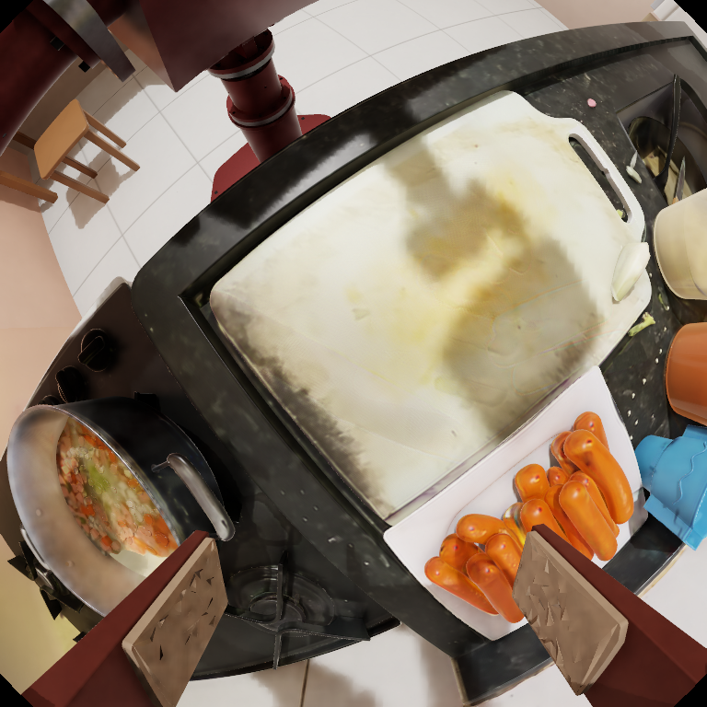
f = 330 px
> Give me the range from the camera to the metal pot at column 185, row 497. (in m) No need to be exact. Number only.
0.23
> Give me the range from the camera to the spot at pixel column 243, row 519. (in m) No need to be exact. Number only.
0.35
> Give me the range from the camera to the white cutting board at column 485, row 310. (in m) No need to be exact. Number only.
0.23
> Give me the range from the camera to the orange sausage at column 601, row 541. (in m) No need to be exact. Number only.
0.19
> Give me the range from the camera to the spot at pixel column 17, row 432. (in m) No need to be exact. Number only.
0.20
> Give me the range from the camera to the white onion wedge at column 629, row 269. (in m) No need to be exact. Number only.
0.21
